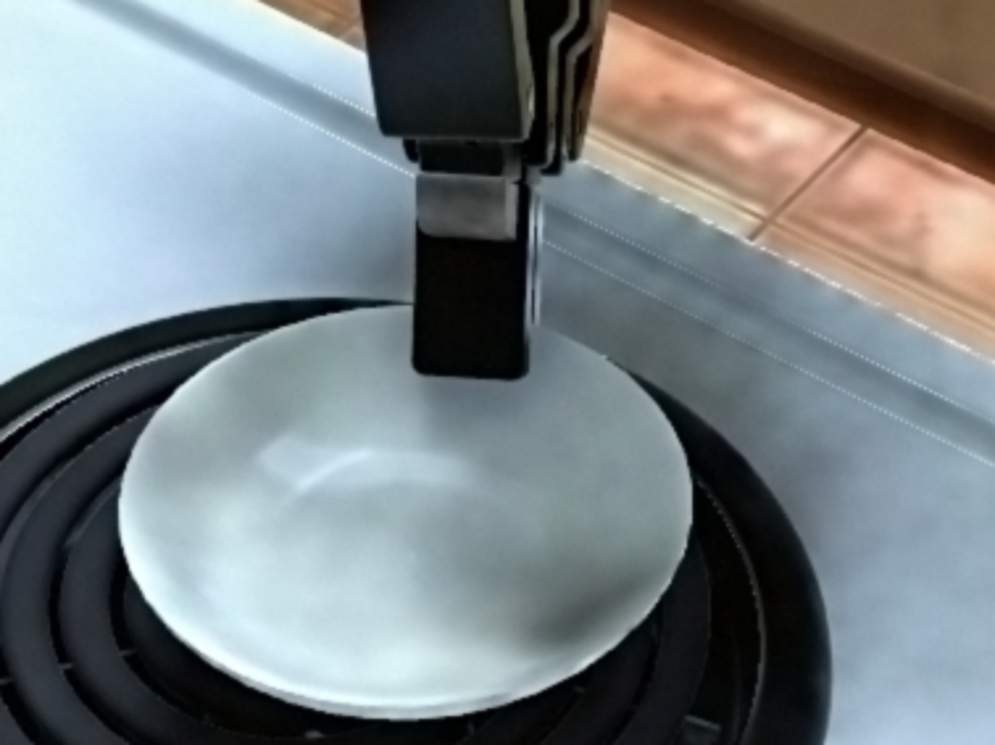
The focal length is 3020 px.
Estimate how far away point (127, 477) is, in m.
0.54
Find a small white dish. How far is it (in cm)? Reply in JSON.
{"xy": [375, 472], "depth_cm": 57.0}
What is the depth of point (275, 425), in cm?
56.9
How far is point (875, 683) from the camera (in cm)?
58.6
